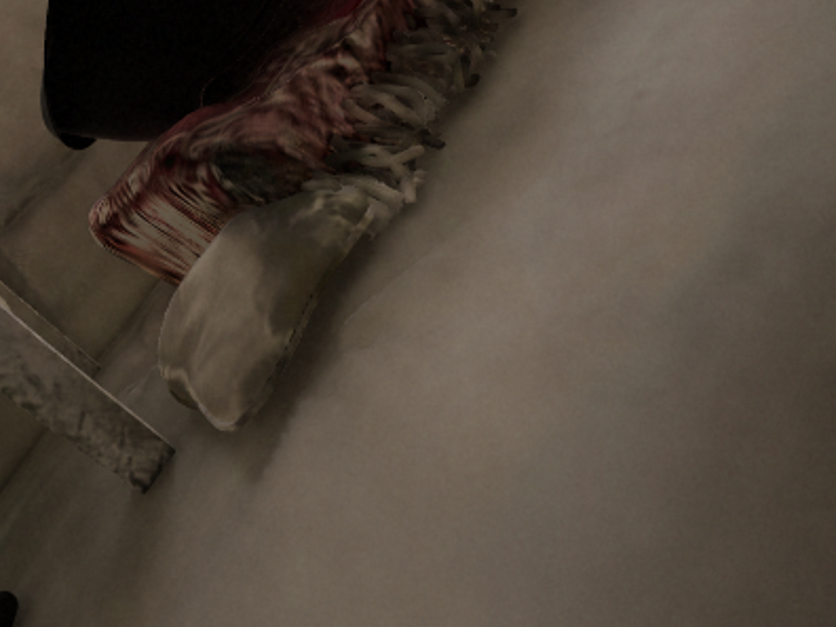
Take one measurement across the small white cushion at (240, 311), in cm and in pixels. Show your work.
Real size ≈ 13.5 cm
Opposite edges: (185, 407), (311, 190)
Apparent size = √((311 − 185)² + (407 − 190)²) = 251 px
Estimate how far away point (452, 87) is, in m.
0.311
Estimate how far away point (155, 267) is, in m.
0.499
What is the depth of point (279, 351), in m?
0.248
